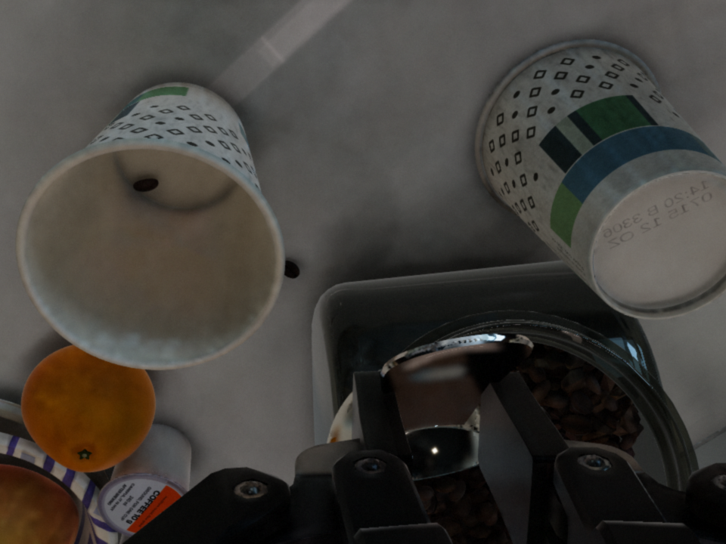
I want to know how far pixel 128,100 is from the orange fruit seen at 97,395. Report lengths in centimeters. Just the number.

13.8

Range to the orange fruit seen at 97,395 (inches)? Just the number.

14.6

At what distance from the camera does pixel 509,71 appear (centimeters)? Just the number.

36.4

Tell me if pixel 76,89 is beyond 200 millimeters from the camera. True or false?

True

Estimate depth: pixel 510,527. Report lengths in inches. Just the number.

5.8

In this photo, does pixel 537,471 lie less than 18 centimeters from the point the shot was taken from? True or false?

True

